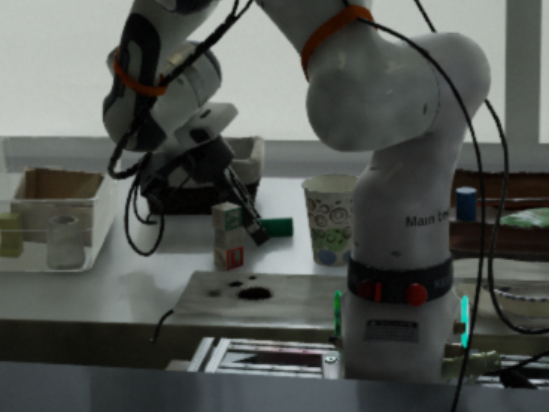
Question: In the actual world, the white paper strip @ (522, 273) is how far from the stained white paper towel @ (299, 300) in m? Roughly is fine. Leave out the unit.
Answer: 0.3

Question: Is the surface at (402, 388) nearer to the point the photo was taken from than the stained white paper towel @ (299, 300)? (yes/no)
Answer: yes

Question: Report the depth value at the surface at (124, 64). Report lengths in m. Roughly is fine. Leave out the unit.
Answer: 2.7

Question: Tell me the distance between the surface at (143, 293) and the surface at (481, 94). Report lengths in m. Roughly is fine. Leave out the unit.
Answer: 0.7

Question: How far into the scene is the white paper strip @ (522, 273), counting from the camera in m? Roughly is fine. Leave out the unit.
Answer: 2.7

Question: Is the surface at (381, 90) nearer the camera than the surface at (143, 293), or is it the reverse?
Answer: surface at (381, 90)

